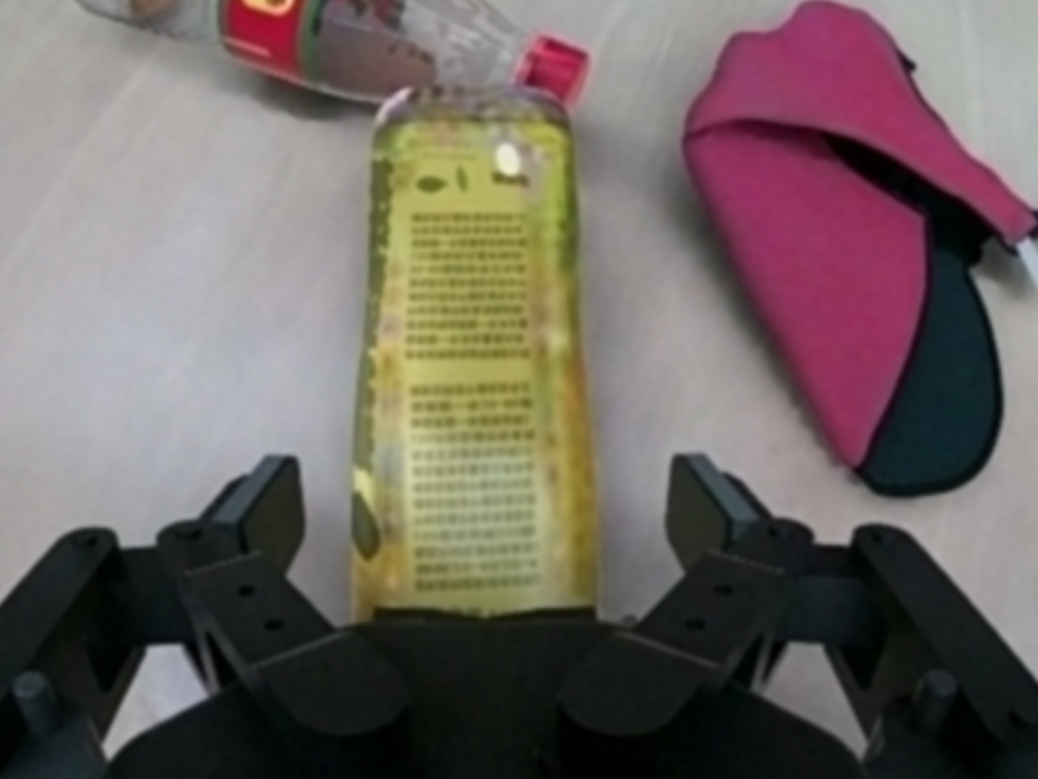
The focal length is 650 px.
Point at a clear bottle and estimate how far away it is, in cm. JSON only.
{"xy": [372, 23], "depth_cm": 18.8}
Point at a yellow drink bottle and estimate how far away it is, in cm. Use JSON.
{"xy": [523, 518], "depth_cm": 13.7}
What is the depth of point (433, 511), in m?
0.138
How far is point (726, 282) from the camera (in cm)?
21.7
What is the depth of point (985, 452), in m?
0.192
